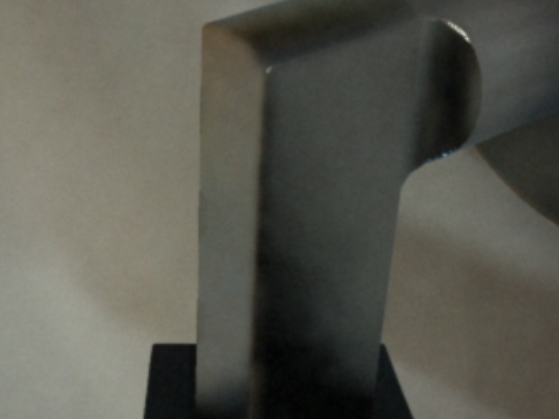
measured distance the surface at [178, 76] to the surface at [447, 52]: 14 centimeters
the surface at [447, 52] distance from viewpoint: 13 centimeters
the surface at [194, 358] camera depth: 18 centimeters
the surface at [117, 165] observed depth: 31 centimeters
